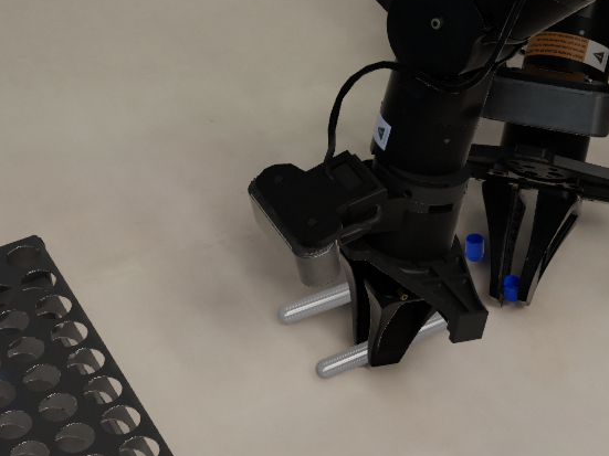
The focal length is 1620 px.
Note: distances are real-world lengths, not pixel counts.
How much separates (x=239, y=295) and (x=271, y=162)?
146mm

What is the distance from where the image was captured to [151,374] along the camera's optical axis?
102.2cm

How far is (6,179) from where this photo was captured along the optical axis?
46.78 inches

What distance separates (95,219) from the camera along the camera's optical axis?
1147 mm

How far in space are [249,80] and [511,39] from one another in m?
0.43

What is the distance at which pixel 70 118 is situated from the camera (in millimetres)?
1244

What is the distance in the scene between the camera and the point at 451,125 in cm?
91.4

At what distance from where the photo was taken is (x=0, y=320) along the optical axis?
3.355ft

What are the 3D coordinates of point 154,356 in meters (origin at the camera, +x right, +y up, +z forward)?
(-0.096, -0.082, 1.035)

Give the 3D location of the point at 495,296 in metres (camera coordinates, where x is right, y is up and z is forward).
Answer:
(0.122, -0.044, 1.033)

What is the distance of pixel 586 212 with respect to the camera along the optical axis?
112.4 centimetres

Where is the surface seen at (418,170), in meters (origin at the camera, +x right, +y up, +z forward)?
(0.065, 0.033, 0.928)

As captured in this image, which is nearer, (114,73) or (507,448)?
(507,448)

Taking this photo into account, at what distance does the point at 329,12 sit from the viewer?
1.34 metres

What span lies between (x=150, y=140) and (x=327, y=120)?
0.441 ft

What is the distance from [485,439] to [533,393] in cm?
4.9

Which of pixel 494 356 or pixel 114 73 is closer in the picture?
pixel 494 356

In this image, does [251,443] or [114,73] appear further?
[114,73]

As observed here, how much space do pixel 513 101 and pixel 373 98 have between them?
281mm

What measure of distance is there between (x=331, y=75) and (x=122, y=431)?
0.41 meters

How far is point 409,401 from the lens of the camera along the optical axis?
39.07 inches
